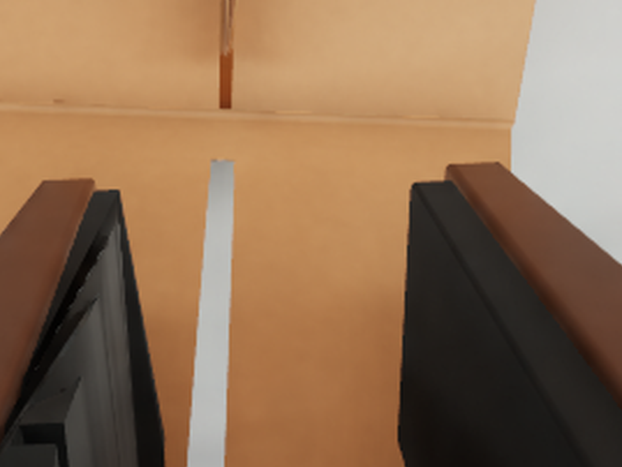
(1) How far are the pincers' tips from the surface at <56, 5>? I need it in millimeters. Answer in JSON.
Solution: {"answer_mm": 77}
